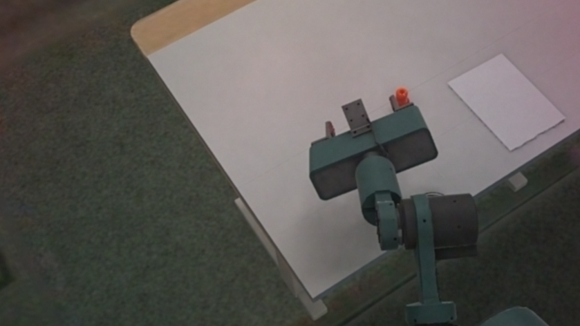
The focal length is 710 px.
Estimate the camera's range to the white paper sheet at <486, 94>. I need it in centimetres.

Around 108.3 cm

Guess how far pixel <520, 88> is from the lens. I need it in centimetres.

Around 108.4 cm

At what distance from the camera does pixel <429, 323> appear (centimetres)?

Around 71.1 cm

